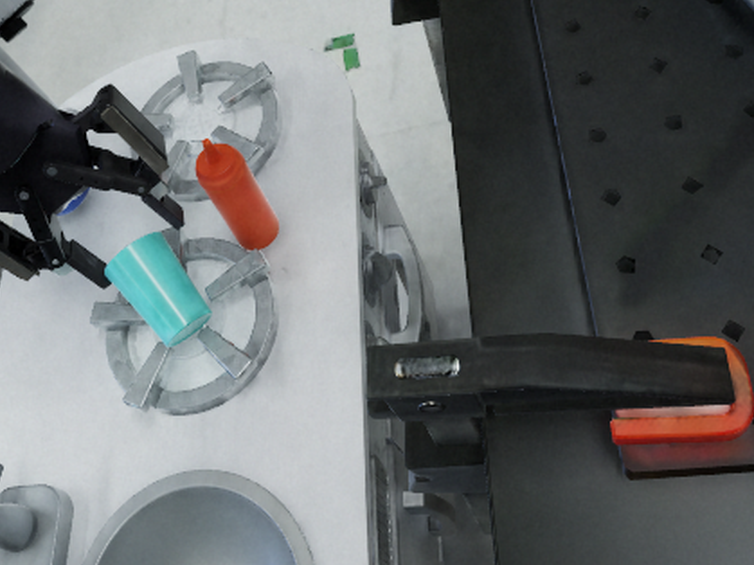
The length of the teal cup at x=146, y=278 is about 7.6 centimetres.
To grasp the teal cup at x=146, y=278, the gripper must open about 4.2 centimetres.
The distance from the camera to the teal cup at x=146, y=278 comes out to 58.0 centimetres.
